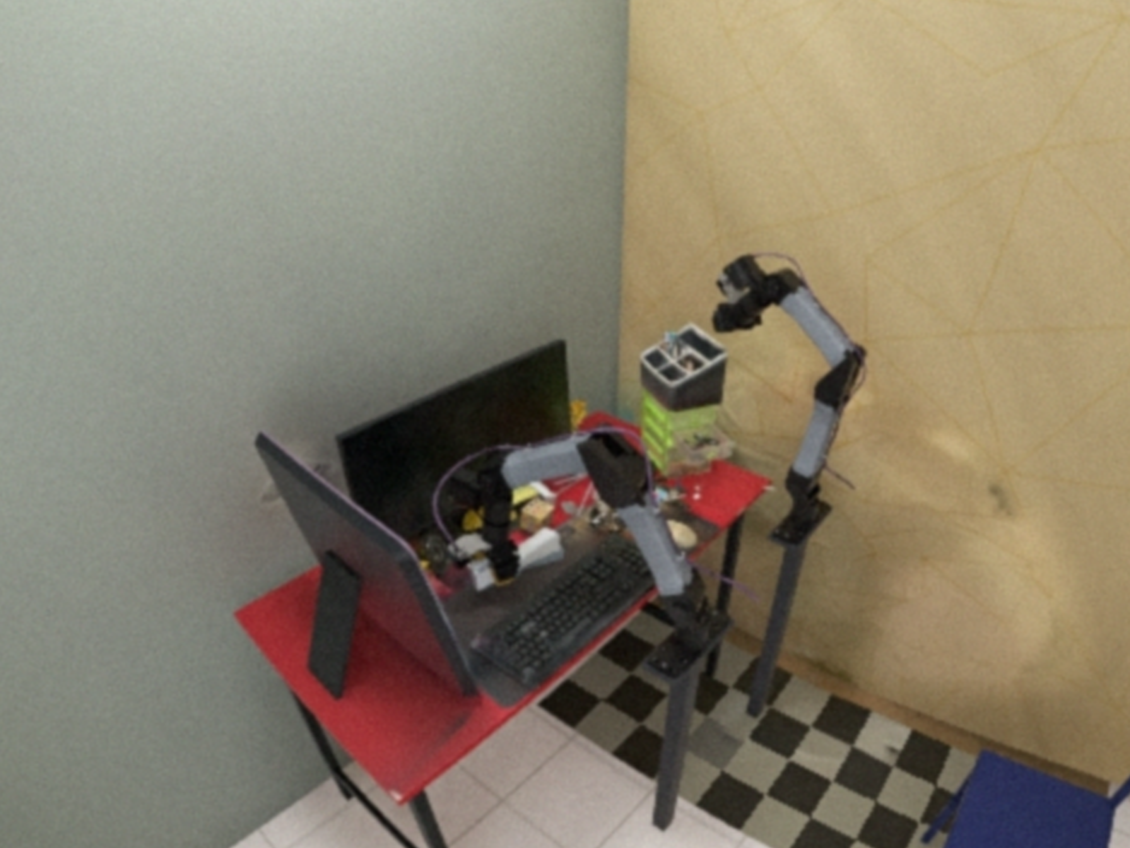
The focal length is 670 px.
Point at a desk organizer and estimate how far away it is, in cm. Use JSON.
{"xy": [707, 389], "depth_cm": 166.2}
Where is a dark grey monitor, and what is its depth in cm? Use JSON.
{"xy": [396, 598], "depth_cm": 98.5}
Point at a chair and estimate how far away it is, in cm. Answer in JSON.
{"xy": [1032, 839], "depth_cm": 107.4}
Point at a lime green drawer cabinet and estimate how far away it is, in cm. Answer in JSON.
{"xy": [671, 439], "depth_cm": 172.3}
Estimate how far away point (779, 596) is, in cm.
170.5
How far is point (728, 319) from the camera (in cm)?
152.8
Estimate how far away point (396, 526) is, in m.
1.308
